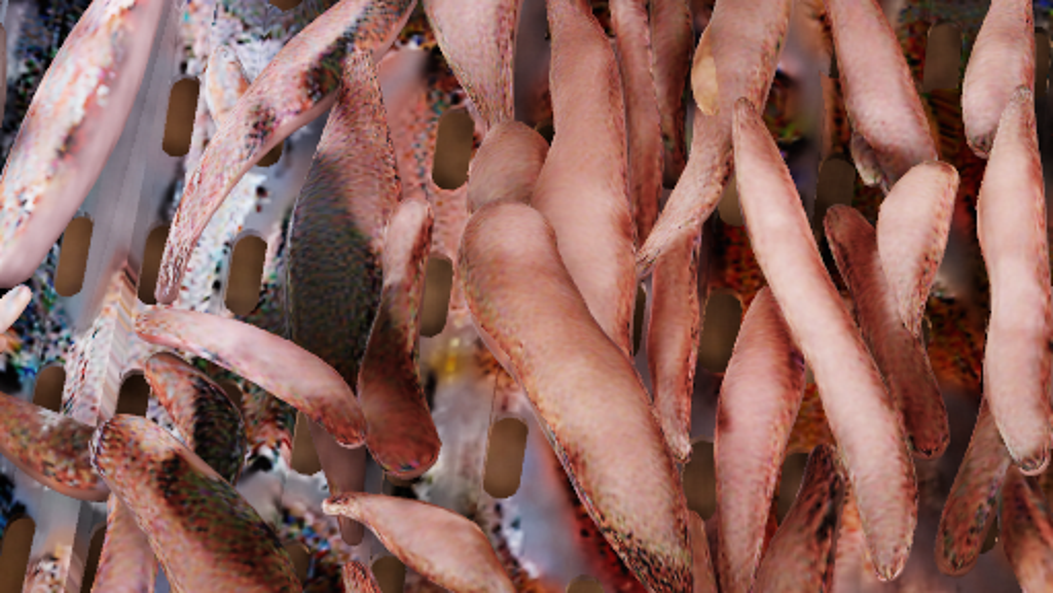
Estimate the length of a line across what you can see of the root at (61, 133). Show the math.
Real size ~ 2.3 cm
Opposite edges: (25, 115), (108, 157)
Size in pixels = sqrt((108 - 25)**2 + (157 - 115)**2) = 93 px
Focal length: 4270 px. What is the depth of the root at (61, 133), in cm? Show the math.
Distance from the camera = focal length * real size / size in pixels = 4270 * 2.3 / 93 = 105.6 cm
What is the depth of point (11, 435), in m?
0.992
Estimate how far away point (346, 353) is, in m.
1.002
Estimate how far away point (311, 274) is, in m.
1.009
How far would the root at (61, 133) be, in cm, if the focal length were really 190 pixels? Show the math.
Distance from the camera = focal length * real size / size in pixels = 190 * 2.3 / 93 = 4.7 cm
